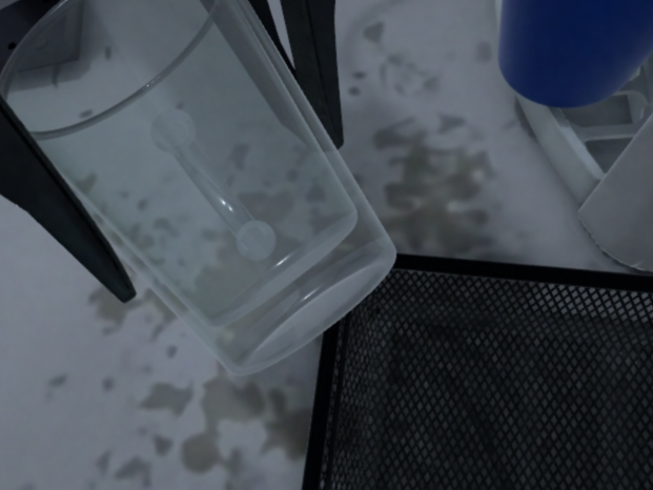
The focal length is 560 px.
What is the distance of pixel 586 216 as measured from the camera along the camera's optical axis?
0.251m

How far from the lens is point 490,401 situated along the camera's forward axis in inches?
9.36

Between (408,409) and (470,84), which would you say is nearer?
(408,409)

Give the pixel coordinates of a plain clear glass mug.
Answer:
[207,148]

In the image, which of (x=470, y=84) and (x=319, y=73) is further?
(x=470, y=84)

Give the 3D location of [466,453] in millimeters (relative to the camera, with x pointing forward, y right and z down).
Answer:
(232, 55, 84)

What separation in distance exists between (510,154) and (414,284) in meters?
0.087

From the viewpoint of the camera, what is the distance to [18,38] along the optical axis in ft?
1.037

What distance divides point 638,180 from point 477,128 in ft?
0.295

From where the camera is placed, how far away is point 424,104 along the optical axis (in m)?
0.290

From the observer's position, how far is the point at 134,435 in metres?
0.248

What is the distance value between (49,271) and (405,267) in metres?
0.187

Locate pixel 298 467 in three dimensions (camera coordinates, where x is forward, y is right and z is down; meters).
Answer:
(0.236, -0.013, 0.095)

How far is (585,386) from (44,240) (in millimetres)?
268

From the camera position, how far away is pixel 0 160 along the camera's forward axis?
100mm

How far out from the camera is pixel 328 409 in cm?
21.1

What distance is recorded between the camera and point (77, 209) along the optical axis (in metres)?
0.115
